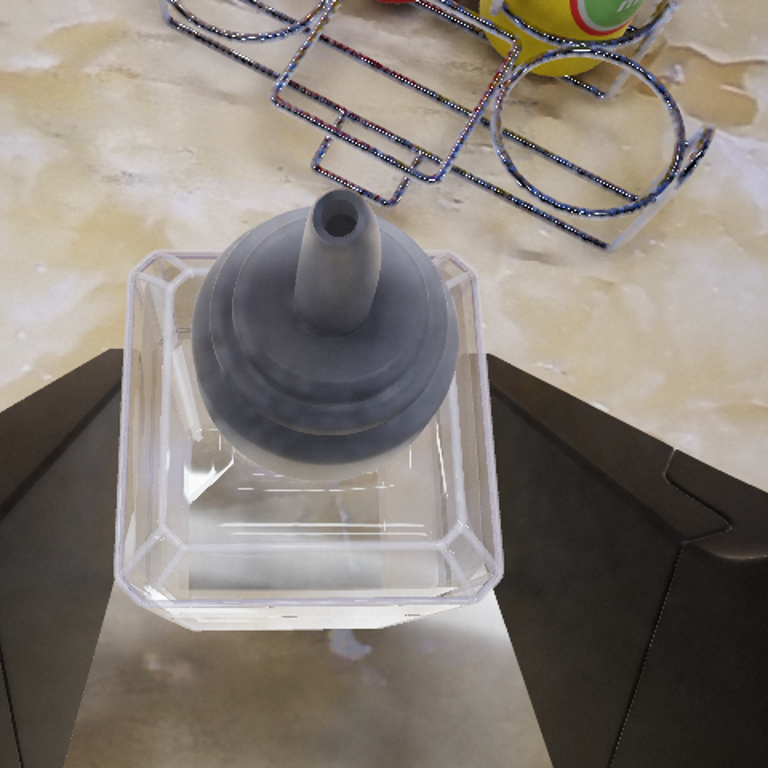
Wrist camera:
how far is the silver wire rack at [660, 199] away from the gripper tips
Reply in plain English.
I estimate 0.153 meters.
